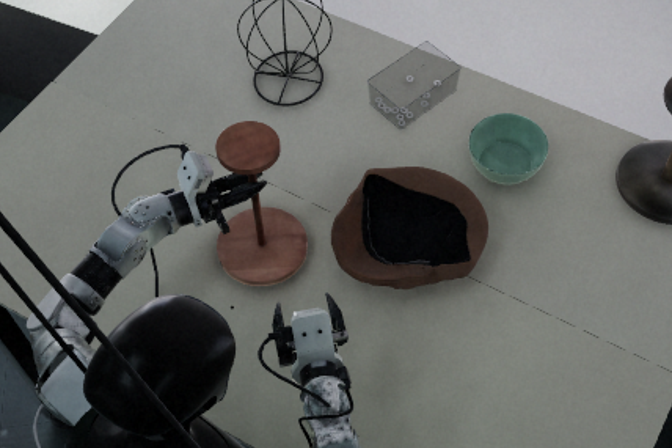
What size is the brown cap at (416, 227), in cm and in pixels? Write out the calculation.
Real size ≈ 24.1 cm
Opposite edges: (331, 227), (487, 227)
Size in pixels = 487 − 331 = 156 px
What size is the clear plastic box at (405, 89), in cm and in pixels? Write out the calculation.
Real size ≈ 15.9 cm
Opposite edges: (378, 109), (450, 58)
Size in pixels = √((450 − 378)² + (109 − 58)²) = 88 px
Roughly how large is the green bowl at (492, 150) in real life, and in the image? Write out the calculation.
Real size ≈ 12.9 cm
Opposite edges: (469, 149), (547, 149)
Size in pixels = 547 − 469 = 78 px
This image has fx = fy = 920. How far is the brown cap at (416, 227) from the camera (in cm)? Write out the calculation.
Depth = focal length × real size ÷ size in pixels = 920 × 24.1 ÷ 156 = 142.1 cm
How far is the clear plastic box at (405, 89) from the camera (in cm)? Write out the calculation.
Depth = focal length × real size ÷ size in pixels = 920 × 15.9 ÷ 88 = 166.2 cm
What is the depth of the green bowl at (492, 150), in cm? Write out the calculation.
Depth = focal length × real size ÷ size in pixels = 920 × 12.9 ÷ 78 = 152.2 cm
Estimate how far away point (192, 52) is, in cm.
173.3
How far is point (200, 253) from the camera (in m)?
1.48
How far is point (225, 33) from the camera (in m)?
1.76
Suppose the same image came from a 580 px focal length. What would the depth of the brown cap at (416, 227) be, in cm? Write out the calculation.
Depth = focal length × real size ÷ size in pixels = 580 × 24.1 ÷ 156 = 89.6 cm
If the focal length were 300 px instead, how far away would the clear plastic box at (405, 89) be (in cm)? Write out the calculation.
Depth = focal length × real size ÷ size in pixels = 300 × 15.9 ÷ 88 = 54.2 cm
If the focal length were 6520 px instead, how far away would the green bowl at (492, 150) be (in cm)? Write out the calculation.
Depth = focal length × real size ÷ size in pixels = 6520 × 12.9 ÷ 78 = 1078.3 cm
